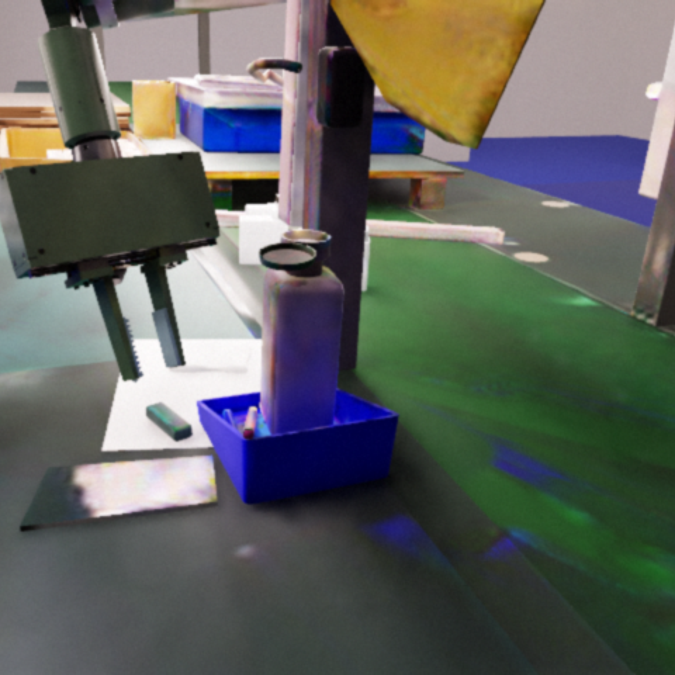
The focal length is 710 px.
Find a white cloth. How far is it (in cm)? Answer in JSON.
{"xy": [227, 353], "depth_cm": 66.0}
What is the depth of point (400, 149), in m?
1.430
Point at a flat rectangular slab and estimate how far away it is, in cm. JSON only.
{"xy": [76, 490], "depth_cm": 46.5}
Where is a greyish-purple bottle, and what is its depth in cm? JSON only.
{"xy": [304, 336], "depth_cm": 49.2}
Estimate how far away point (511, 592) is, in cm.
39.3
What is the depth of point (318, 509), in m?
0.458
